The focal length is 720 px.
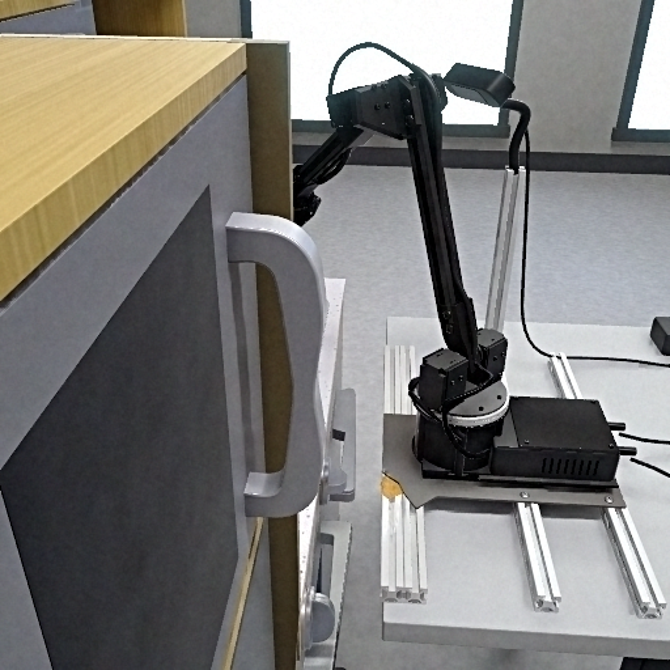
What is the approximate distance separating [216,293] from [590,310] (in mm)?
2278

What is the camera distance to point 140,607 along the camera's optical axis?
218 millimetres

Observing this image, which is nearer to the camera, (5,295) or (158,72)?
(5,295)

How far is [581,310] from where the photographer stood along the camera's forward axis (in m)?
2.391

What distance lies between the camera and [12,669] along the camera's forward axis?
14.0 centimetres

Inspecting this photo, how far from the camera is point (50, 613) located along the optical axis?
0.510ft

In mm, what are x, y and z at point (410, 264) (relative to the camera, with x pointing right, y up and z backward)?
(284, 265, -2702)

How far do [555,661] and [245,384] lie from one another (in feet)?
3.623

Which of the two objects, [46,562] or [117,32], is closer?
[46,562]

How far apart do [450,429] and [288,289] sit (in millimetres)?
367

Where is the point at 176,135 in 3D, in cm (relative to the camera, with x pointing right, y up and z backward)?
(-5.4, 6.8, -24.3)

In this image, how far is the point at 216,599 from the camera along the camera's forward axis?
1.082 ft

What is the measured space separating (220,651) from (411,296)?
7.114ft

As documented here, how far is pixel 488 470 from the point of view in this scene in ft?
2.308

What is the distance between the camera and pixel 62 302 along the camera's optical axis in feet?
0.509

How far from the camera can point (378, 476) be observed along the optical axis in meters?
1.655

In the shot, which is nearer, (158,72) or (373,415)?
(158,72)
